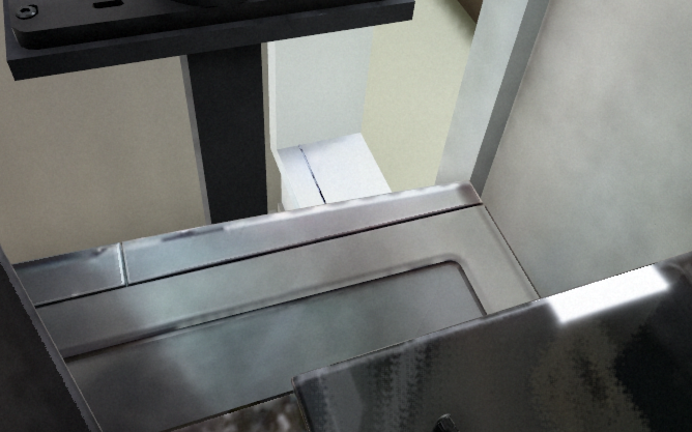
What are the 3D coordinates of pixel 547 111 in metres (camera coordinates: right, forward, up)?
(0.123, 0.396, 0.064)

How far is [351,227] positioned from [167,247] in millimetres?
99

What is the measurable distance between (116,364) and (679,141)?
28.1cm

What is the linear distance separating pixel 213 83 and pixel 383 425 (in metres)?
0.238

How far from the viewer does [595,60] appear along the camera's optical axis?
34.5cm

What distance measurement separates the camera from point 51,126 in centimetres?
101.1

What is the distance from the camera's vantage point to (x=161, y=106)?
105.2 cm

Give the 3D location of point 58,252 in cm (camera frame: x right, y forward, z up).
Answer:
(-53.3, 122.6, -6.7)

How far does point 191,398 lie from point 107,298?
0.069m

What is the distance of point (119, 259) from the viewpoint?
0.340 m

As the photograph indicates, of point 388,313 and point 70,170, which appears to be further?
point 70,170

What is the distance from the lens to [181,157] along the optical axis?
1.152 metres

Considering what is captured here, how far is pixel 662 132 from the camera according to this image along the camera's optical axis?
311mm

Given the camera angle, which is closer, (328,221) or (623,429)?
(623,429)

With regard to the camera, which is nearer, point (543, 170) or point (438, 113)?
point (543, 170)

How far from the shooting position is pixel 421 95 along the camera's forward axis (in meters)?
1.715

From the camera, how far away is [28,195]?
1.098 meters

